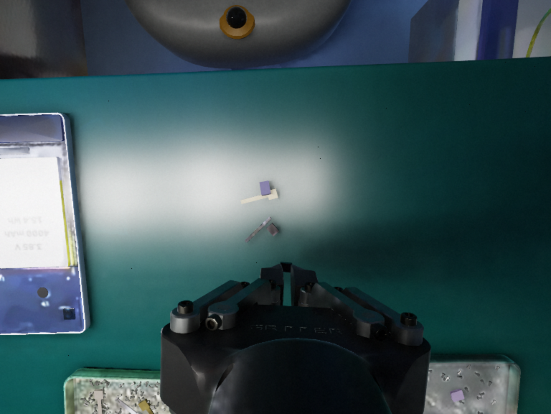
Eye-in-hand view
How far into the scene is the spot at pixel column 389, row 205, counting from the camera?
About 10.2 in from the camera.
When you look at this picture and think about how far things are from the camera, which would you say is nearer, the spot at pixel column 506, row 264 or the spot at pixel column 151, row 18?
Closer: the spot at pixel column 506, row 264
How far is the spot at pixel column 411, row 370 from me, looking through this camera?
About 4.2 in from the camera.
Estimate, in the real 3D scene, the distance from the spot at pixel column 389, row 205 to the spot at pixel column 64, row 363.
They're about 11.3 in apart.
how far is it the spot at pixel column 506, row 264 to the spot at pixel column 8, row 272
Estimated: 15.0 in.
